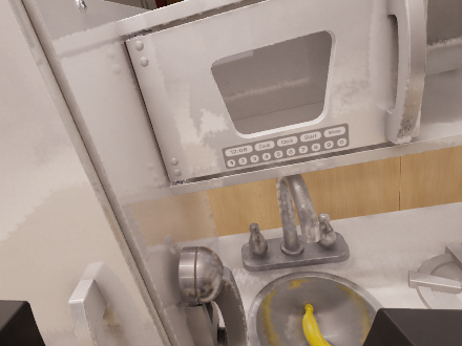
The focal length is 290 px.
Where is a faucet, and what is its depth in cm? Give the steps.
Location: (300, 257)
Edges: (241, 257), (347, 245)
Apparent size = sqrt((347 - 241)^2 + (257 - 245)^2) = 107 px
Actual size: about 15.2 cm
Distance = focal length * actual size / apparent size = 290 * 15.2 / 107 = 41.2 cm
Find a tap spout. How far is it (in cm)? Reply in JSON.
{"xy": [298, 186], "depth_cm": 30.8}
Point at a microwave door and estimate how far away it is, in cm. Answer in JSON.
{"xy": [225, 73], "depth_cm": 24.1}
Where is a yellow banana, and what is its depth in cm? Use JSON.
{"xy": [315, 334], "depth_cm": 36.8}
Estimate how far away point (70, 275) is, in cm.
18.6
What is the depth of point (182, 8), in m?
0.214
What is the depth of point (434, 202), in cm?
95.8
